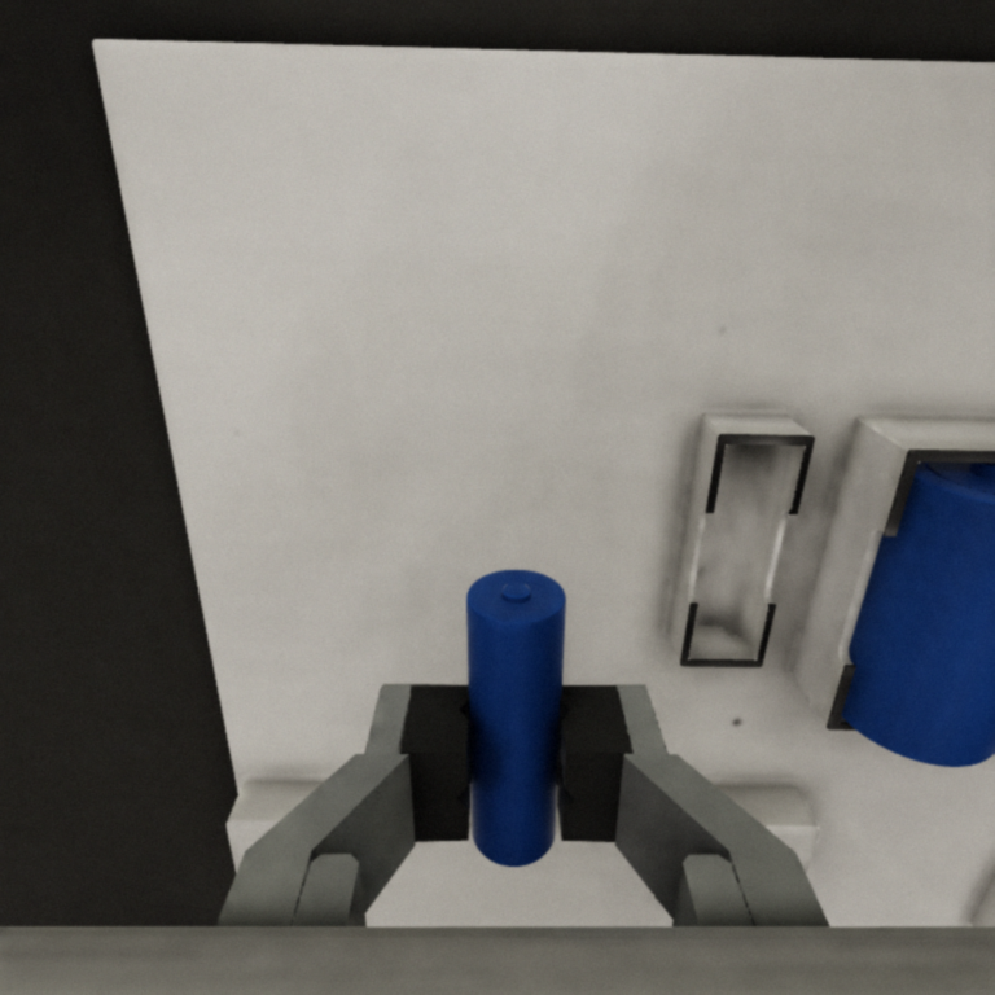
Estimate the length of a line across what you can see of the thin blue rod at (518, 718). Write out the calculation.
Real span ≈ 1.4 cm
Edge pixels: (470, 718), (558, 718)
Apparent span = 558 - 470 = 88 px
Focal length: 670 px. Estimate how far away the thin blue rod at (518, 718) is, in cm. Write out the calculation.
Distance from the camera = focal length × real span / apparent span = 670 × 1.4 / 88 = 10.7 cm
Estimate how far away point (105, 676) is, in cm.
17.6
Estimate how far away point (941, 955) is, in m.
0.061
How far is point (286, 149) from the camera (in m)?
0.118
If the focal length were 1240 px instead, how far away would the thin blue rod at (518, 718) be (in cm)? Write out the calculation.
Distance from the camera = focal length × real span / apparent span = 1240 × 1.4 / 88 = 19.7 cm
